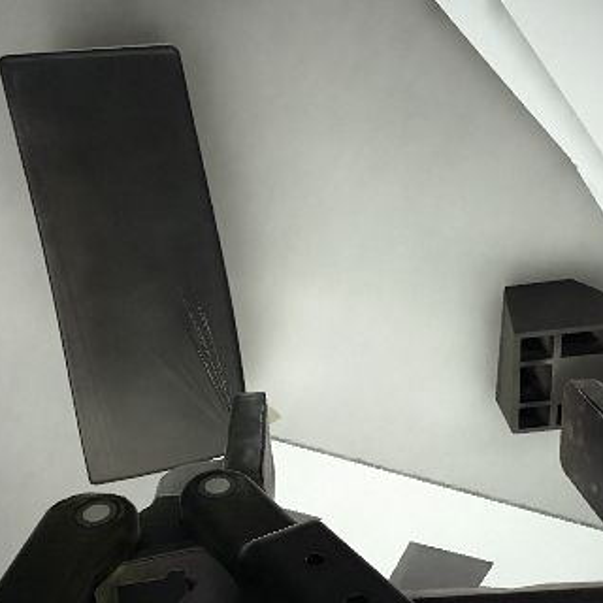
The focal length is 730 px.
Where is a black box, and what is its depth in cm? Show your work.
Location: (146, 283)
Edge pixels: (47, 271), (220, 233)
Span in the image = √((220 − 47)² + (271 − 233)²) = 177 px
True span ≈ 5.0 cm
Distance = focal length × true span / span in the image = 730 × 5.0 / 177 = 20.6 cm
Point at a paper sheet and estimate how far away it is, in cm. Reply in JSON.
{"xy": [539, 87], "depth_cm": 23.0}
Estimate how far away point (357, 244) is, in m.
0.255
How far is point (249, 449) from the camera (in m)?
0.133
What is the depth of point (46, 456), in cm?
29.2
